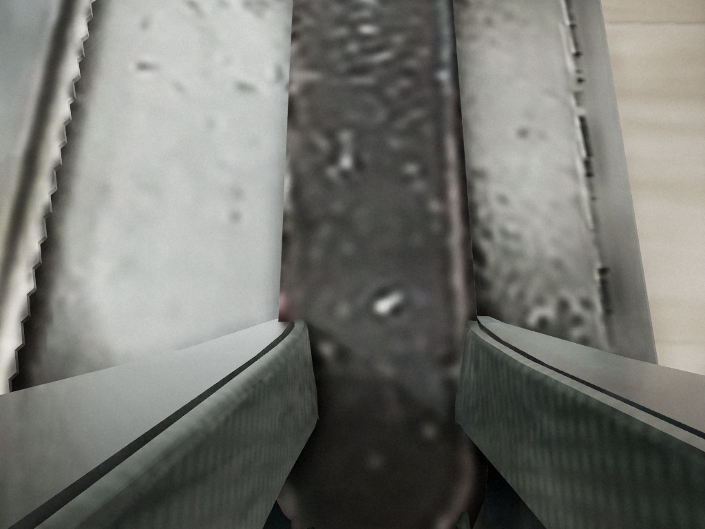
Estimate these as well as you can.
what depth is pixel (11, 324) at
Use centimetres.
7.9 centimetres.
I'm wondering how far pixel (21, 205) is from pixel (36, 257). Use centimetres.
0.7 centimetres.
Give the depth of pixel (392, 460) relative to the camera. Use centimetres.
6.5 centimetres.
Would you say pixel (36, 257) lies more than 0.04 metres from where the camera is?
Yep.
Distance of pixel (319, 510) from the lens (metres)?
0.063 metres.
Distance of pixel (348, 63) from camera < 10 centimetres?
Yep.
